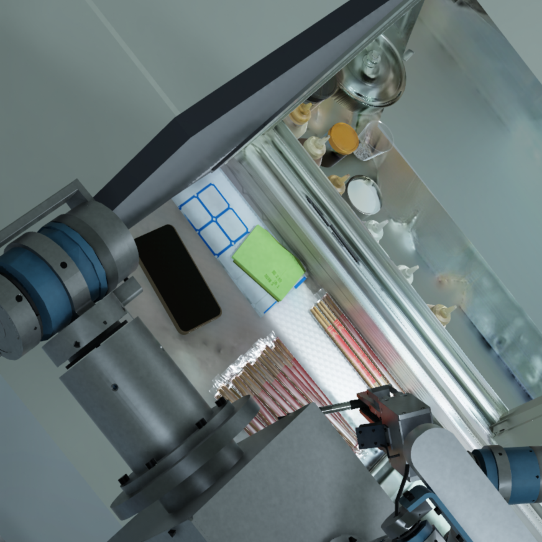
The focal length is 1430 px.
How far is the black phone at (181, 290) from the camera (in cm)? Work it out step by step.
Physical size ~ 15.1 cm
Edges: (149, 232), (202, 326)
Size in the image = sqrt((202 - 149)**2 + (326 - 232)**2) = 108 px
Distance = focal length * physical size / size in the image = 1430 * 15.1 / 108 = 199.9 cm
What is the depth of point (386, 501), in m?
1.335
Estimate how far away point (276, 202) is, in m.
2.092
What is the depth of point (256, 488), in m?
1.265
